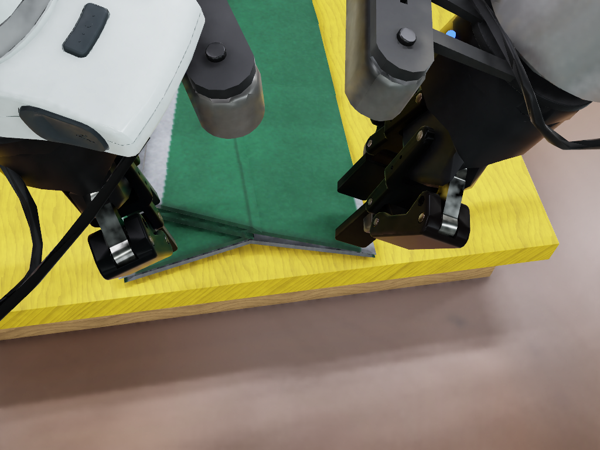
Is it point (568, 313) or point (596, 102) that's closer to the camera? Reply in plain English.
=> Between point (568, 313) and point (596, 102), the lens is nearest to point (568, 313).
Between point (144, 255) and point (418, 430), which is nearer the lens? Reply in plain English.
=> Between point (144, 255) and point (418, 430), the nearer to the camera turns out to be point (144, 255).
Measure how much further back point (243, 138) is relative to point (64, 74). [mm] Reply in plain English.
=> Point (243, 138) is more remote from the camera than point (64, 74) by 287 mm.
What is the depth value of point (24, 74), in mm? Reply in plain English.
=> The camera sees point (24, 74) at a depth of 314 mm.
